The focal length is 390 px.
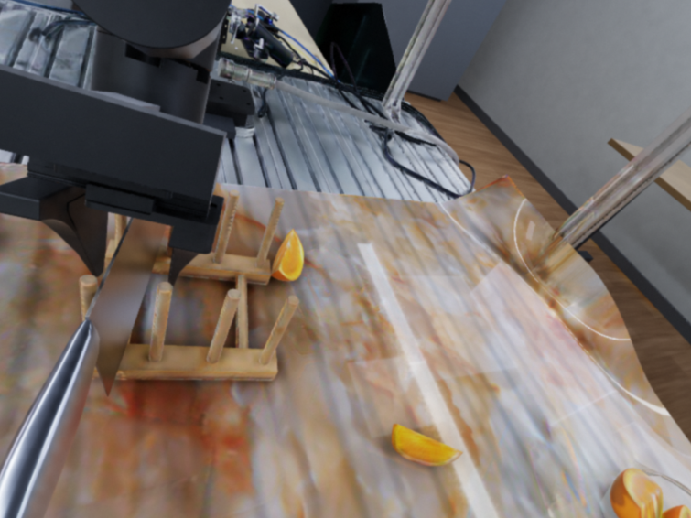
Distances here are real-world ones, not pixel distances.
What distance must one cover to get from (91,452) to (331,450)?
0.180 metres

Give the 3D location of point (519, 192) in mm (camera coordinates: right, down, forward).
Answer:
(310, -119, 698)

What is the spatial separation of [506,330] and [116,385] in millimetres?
465

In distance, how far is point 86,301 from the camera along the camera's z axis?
0.249 metres

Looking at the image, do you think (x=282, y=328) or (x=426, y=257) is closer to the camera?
(x=282, y=328)

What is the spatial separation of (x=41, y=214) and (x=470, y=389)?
1.382 ft

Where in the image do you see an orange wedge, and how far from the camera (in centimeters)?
(407, 440), 34.7 centimeters

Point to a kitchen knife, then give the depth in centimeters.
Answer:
(112, 313), 27.2 centimeters

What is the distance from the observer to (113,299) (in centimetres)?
27.2

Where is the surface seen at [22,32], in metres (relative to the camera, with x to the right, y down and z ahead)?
(-0.495, -0.348, 0.597)

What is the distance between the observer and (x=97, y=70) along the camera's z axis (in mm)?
192

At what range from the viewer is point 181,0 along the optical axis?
0.132 m

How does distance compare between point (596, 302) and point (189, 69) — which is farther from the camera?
point (596, 302)

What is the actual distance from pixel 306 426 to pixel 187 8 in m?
0.313

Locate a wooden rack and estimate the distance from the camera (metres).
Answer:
(156, 366), 0.312 metres

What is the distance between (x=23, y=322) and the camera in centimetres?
31.1

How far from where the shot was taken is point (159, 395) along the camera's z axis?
31.3 centimetres

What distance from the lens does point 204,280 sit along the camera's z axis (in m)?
0.405

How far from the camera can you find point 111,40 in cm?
18.5
